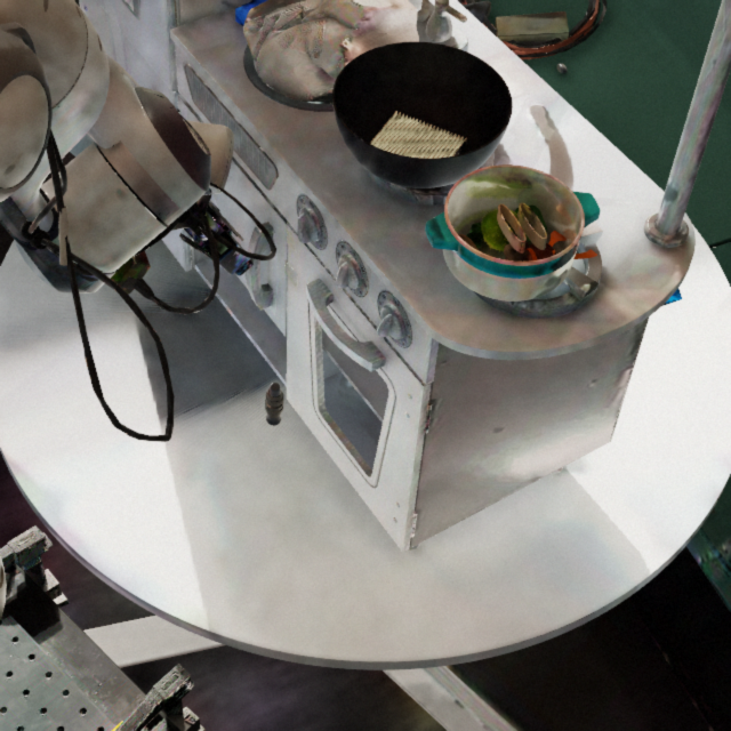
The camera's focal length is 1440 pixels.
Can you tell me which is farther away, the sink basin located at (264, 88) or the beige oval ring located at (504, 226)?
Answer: the sink basin
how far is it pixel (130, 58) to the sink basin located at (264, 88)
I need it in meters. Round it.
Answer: ~0.3 m
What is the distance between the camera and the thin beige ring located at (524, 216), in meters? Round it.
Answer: ~1.3 m
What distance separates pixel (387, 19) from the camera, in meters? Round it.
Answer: ~1.5 m
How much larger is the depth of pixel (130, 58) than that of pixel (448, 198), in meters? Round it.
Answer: ~0.4 m
